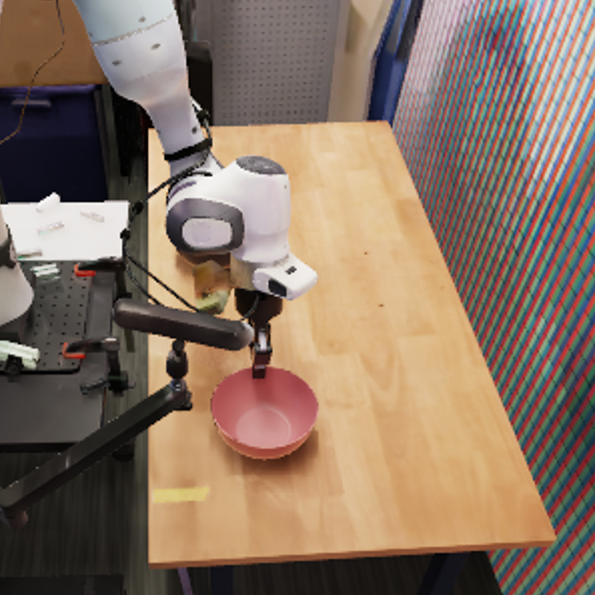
Prompt: How much further from the camera does the point at (379, 187) appear to be than the light red bowl at (283, 411) in metres?
Response: Approximately 0.53 m.

Prompt: How much distance separates the camera from the point at (355, 161) in metres?
Response: Approximately 1.85 m.

Prompt: What's the range from the camera to the point at (275, 345) in metres?
Response: Approximately 1.37 m.

Prompt: Report the depth difference of the point at (527, 577) with respect to the point at (175, 515). (Unit: metres)
Response: Approximately 0.61 m.

Prompt: Which one is more distant from the lens: the point at (265, 315) or the point at (543, 19)?
Response: The point at (543, 19).

Prompt: Please estimate how far the point at (275, 345) lies from the light red bowl at (283, 411). (Unit: metres)
Response: Approximately 0.17 m.

